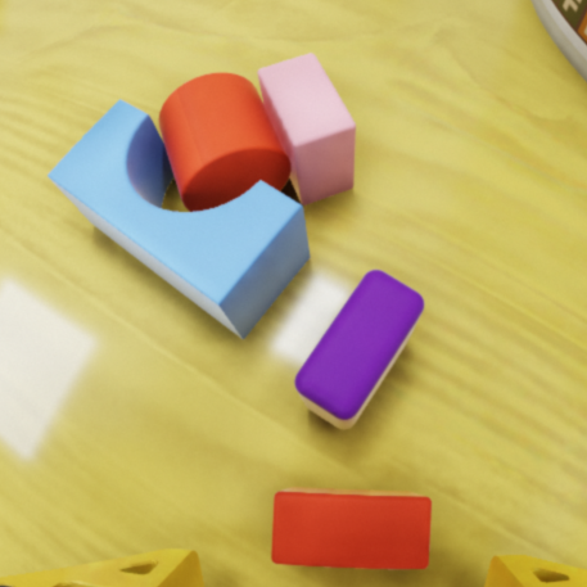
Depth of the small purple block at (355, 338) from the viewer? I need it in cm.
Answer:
9.6 centimetres
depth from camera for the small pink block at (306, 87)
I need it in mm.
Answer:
119 millimetres
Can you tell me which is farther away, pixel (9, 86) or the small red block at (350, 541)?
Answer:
Pixel (9, 86)
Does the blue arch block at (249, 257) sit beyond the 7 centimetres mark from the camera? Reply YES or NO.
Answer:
YES
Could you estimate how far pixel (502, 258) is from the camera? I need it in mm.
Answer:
130 millimetres
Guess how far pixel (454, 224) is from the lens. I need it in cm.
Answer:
13.4 centimetres
